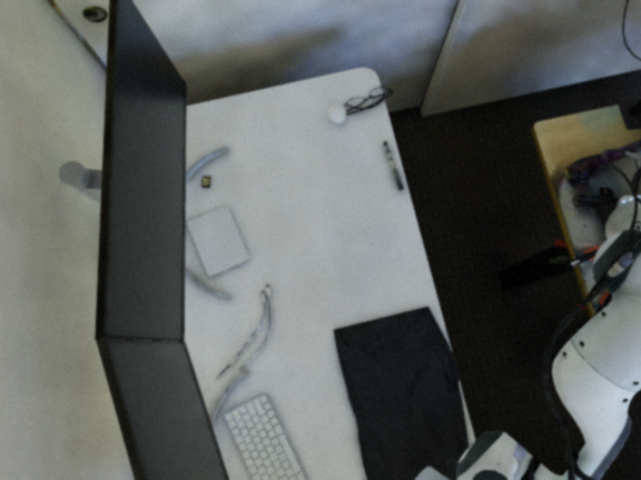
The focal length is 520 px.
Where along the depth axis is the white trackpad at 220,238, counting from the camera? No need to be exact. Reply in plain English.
Looks like 1.3 meters.
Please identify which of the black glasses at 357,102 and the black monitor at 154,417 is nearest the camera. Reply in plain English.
The black monitor.
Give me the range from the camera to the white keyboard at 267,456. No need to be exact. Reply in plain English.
Approximately 1.2 meters.
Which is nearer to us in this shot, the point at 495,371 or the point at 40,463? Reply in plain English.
The point at 40,463 is nearer the lens.
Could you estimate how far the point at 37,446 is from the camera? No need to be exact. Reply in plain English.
Depth: 0.8 meters.
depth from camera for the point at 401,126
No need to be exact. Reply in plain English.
2.2 meters.
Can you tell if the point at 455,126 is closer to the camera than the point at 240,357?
no
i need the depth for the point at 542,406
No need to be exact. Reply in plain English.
Roughly 2.0 meters from the viewpoint.
